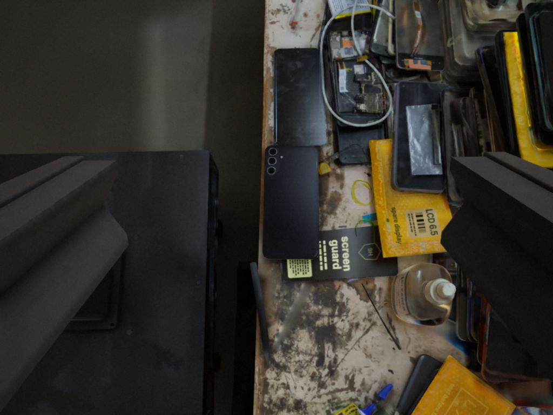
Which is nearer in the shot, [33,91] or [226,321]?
[226,321]

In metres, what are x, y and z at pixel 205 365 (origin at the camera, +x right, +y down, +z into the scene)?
(-0.138, 0.307, 0.856)

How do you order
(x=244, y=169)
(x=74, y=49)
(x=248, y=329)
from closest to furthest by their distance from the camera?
(x=248, y=329) → (x=244, y=169) → (x=74, y=49)

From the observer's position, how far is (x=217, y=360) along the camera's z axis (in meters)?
1.114

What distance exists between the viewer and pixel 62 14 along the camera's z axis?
1.534 meters

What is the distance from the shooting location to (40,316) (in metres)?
0.069

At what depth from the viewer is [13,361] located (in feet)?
0.201

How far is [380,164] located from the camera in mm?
583

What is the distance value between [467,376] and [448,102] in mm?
339

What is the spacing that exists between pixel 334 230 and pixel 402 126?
0.543ft

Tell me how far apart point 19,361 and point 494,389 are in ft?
1.839

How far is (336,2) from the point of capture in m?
0.656

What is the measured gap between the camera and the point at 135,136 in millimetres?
1410

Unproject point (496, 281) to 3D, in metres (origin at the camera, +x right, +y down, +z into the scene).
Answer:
(0.040, 0.013, 0.079)

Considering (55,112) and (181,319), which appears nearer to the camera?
(181,319)

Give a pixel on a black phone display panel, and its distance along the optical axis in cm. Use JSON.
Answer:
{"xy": [304, 96], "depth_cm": 62.6}

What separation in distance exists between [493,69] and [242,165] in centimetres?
91.8

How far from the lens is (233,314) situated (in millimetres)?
1261

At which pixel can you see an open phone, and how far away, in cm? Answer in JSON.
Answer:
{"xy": [364, 85], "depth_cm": 61.7}

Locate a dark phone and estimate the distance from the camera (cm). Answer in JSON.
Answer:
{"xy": [300, 221], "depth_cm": 57.6}
